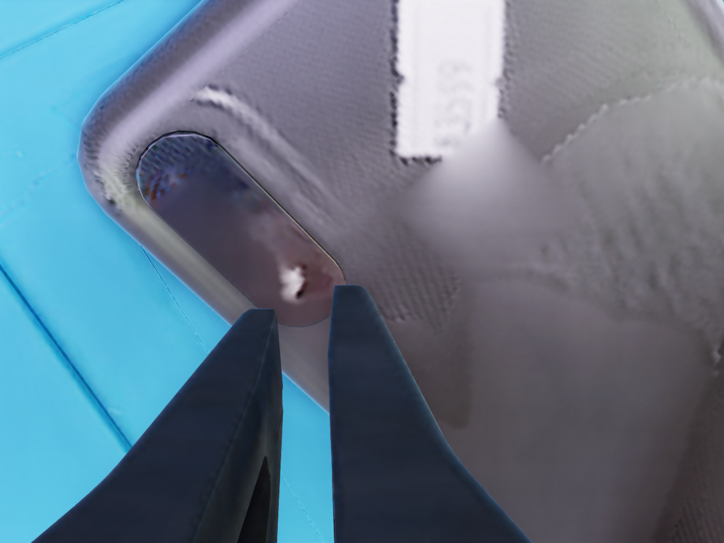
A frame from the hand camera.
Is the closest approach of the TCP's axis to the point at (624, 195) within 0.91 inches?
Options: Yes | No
No
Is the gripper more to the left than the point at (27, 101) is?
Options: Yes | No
No
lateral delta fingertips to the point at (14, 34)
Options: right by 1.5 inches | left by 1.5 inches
left by 1.5 inches
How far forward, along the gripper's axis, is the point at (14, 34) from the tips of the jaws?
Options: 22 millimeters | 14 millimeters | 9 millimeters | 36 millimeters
36 millimeters
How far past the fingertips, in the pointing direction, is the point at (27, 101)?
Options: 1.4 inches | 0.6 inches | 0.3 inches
1.4 inches
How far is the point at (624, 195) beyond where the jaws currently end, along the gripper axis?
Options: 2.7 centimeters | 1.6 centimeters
2.7 centimeters
